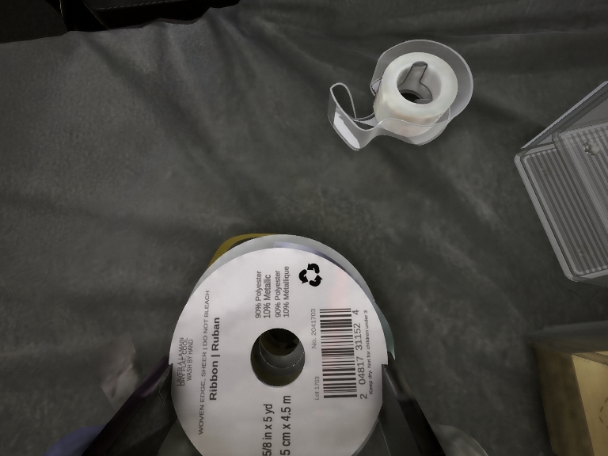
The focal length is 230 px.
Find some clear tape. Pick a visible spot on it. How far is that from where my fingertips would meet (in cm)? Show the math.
Where the fingertips would meet: at (282, 356), depth ≈ 10.2 cm
Clear tape: at (414, 68), depth ≈ 13.6 cm
Ahead = object depth − fingertip depth = 13.6 − 10.2 = 3.4 cm
Right of the fingertips ≈ 7.6 cm
Down from the fingertips ≈ -15.4 cm
Total distance = √(ahead² + right² + down²) = √(3.4² + 7.6² + (-15.4)²) = 17.5 cm
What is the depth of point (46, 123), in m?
0.162
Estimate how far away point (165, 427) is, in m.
0.078
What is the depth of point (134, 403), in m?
0.069
